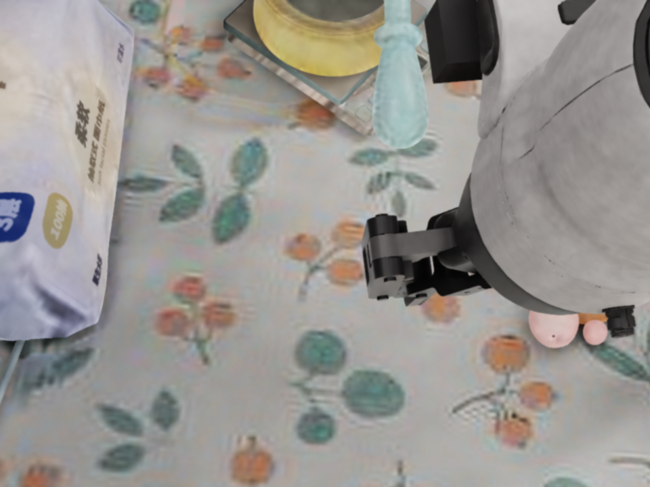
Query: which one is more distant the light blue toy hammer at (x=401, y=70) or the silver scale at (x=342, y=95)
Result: The farther one is the silver scale.
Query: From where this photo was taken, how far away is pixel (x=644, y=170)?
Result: I'd estimate 43.9 centimetres.
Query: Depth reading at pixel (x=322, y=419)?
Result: Looks like 95.3 centimetres.
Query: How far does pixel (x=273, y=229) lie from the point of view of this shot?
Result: It's about 101.4 centimetres away.
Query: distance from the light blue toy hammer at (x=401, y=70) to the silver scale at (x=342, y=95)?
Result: I get 15.5 centimetres.
